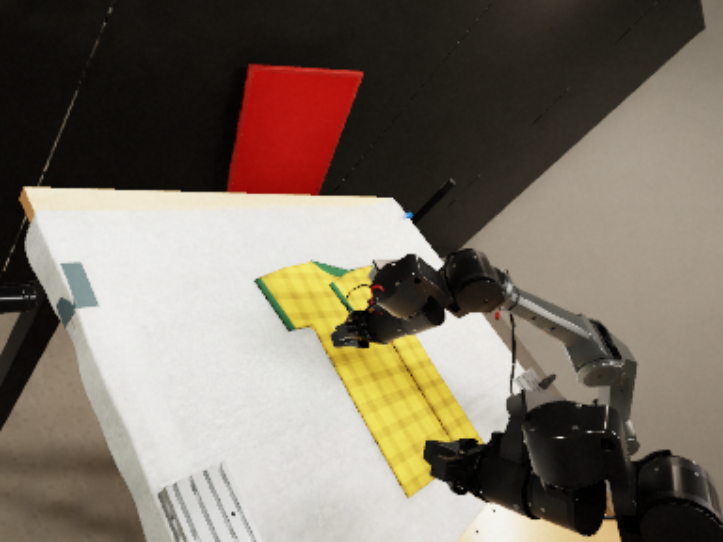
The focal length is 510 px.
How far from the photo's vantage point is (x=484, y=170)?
2396 mm

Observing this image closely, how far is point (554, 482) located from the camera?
42.3 centimetres

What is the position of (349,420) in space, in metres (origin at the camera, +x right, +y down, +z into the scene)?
(-0.018, 0.217, 0.735)

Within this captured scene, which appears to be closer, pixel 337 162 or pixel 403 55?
pixel 403 55

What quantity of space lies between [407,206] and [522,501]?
1845 millimetres

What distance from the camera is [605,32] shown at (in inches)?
75.44

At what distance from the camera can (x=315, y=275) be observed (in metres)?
0.90

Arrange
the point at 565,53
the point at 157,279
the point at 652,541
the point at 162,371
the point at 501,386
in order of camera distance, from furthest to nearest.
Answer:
the point at 565,53 > the point at 501,386 > the point at 157,279 > the point at 162,371 > the point at 652,541

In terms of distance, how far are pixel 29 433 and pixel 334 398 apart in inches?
33.89

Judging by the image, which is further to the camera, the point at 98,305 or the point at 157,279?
the point at 157,279

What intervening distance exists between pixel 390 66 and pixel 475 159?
0.94 meters

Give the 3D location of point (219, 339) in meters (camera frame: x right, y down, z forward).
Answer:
(-0.190, 0.092, 0.680)

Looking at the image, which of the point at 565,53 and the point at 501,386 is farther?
the point at 565,53

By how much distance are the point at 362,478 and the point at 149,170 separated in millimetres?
890

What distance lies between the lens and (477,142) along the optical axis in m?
2.09

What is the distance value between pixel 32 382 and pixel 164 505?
967 millimetres

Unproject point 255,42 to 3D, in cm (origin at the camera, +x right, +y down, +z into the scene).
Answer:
(-22.3, -48.0, 106.8)

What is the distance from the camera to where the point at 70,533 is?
1.10m

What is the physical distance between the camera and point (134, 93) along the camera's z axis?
100.8 cm

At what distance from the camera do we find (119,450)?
0.54m

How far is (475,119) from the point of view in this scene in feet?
6.28

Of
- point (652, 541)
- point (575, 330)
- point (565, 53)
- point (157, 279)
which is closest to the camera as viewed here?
point (652, 541)

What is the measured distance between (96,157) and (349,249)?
0.58 m
